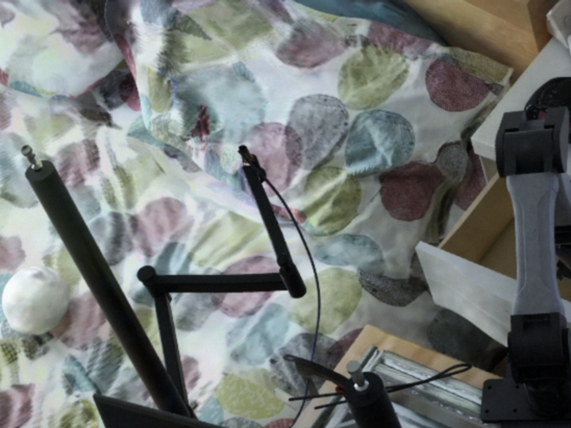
Looking at the white ball, how wide is it? -> about 0.12 metres
I want to know how far the white ball is from the camera. -> about 3.07 metres
